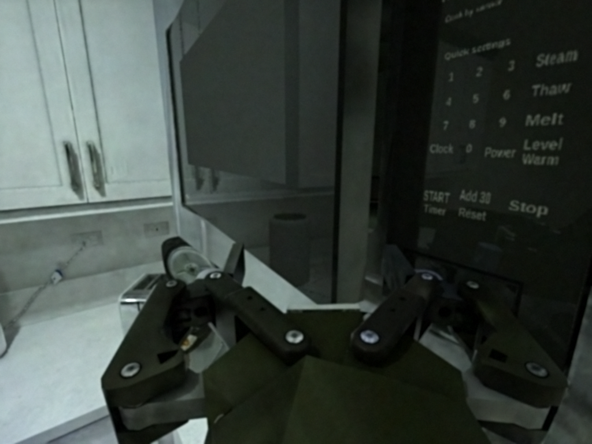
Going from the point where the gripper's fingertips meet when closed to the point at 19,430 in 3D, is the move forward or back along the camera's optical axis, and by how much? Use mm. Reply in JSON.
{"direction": "forward", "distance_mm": 571}

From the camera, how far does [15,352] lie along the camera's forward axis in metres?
1.064

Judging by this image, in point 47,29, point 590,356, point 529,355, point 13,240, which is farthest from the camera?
point 13,240

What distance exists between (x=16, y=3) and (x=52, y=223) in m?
0.769

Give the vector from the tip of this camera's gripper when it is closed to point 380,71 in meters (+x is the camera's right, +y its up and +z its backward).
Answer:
(0.184, 0.367, -0.492)

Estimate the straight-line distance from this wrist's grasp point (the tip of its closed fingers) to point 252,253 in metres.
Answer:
0.132

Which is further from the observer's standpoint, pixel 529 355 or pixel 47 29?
pixel 47 29

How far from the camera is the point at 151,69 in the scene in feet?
3.455

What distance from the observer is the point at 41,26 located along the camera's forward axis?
86.2 cm

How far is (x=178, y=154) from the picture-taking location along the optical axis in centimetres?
60.5

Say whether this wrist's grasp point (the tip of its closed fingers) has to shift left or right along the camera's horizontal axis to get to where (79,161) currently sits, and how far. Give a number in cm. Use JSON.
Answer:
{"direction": "left", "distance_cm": 71.9}

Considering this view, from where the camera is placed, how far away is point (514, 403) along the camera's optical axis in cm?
9.1

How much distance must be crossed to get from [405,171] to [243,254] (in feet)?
0.390

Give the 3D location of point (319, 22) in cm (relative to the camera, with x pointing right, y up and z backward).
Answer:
(1.4, 11.8, -17.5)

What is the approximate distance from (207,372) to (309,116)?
16.0cm

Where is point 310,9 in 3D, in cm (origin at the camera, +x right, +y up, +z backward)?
(0.9, 12.9, -18.1)

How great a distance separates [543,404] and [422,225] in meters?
0.118

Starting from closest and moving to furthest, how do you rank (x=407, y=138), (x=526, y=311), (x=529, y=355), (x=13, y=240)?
1. (x=529, y=355)
2. (x=526, y=311)
3. (x=407, y=138)
4. (x=13, y=240)

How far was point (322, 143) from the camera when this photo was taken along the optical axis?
188mm

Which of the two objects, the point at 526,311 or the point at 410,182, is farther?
the point at 410,182

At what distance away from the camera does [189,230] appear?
0.603 m

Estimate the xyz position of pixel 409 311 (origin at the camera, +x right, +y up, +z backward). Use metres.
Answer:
(0.042, -0.034, -0.111)

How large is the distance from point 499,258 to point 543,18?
114mm

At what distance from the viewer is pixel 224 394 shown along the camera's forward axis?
87 millimetres

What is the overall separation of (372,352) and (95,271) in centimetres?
158.3

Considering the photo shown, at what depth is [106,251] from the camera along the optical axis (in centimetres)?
136.6

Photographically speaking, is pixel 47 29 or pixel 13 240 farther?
pixel 13 240
